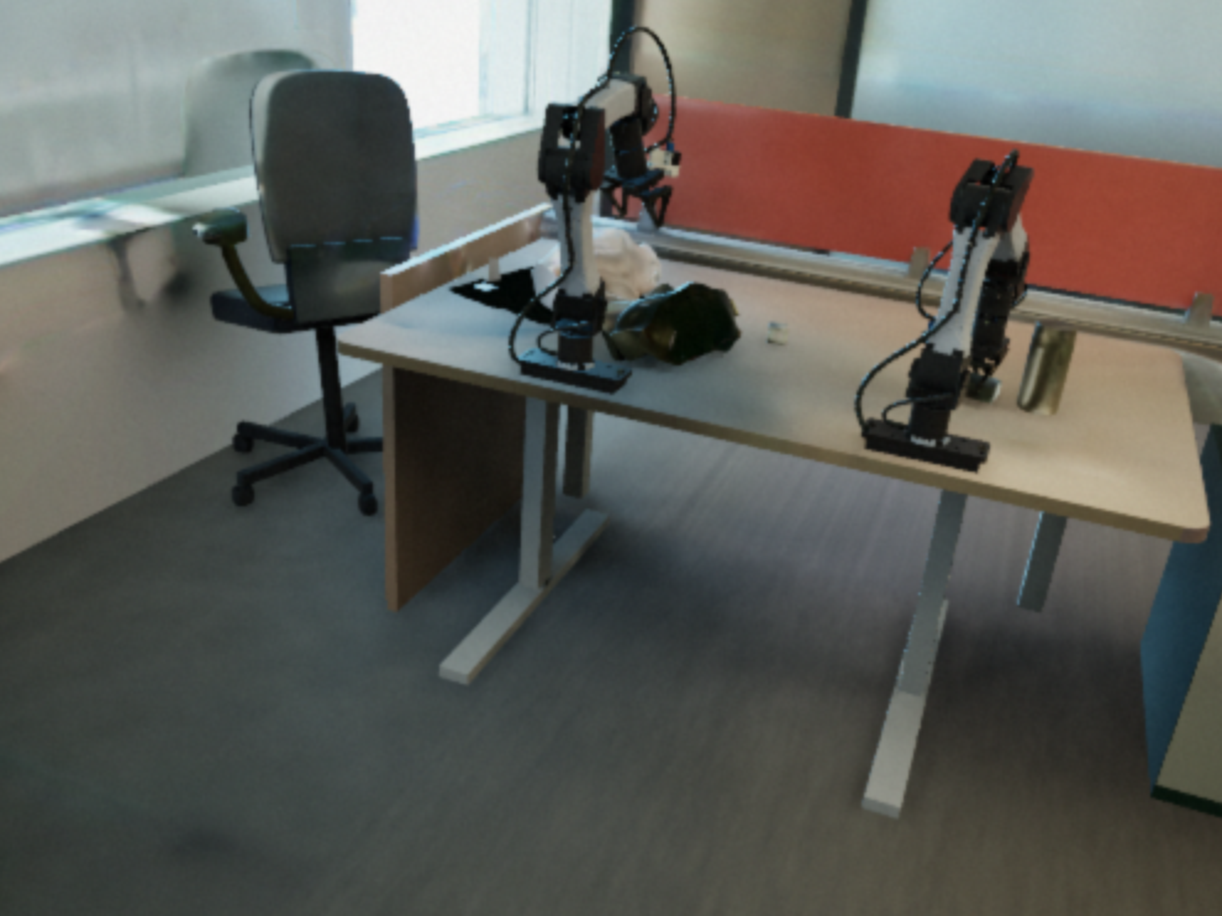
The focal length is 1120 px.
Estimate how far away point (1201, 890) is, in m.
1.996
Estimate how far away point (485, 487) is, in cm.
290.2
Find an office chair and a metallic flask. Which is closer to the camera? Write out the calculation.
Office chair: pixel (339, 183), depth: about 281.3 cm
Metallic flask: pixel (1050, 391), depth: about 198.7 cm
Comparison: 198.7 < 281.3
Closer to the camera: metallic flask
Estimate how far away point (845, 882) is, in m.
1.947
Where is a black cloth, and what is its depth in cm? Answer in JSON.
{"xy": [514, 297], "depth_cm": 238.1}
